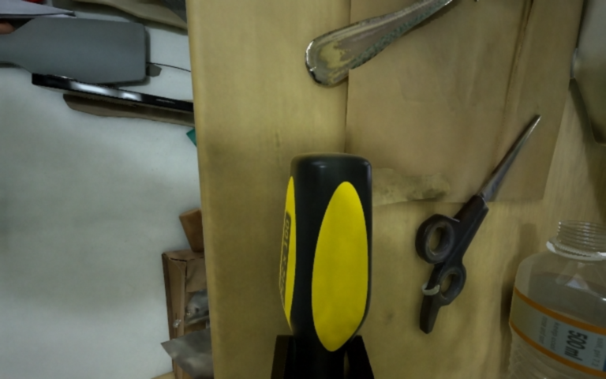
Is pixel (x=514, y=227) more than 10 cm from where the picture was taken? Yes or no? yes
Is the black scissors at pixel (x=450, y=238) more than 30 cm from where the picture was taken? Yes or no? no
Is the metal utensil at pixel (x=332, y=51) more than 20 cm from where the picture was taken? Yes or no? no
Is pixel (x=155, y=186) more than 50 cm from where the picture was taken? Yes or no? no
Is pixel (x=492, y=285) more than 30 cm from where the picture was taken? Yes or no? no
